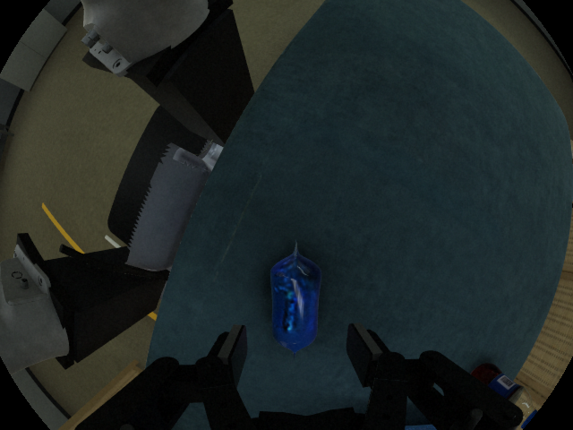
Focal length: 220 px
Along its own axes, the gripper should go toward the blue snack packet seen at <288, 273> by 0.5 centimetres left and 3.1 centimetres up.
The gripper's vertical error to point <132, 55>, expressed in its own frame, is 26.3 centimetres up.
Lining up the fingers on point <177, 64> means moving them 14.2 centimetres left and 26.3 centimetres up.
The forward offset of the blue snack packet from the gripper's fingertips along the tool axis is 4.4 centimetres.
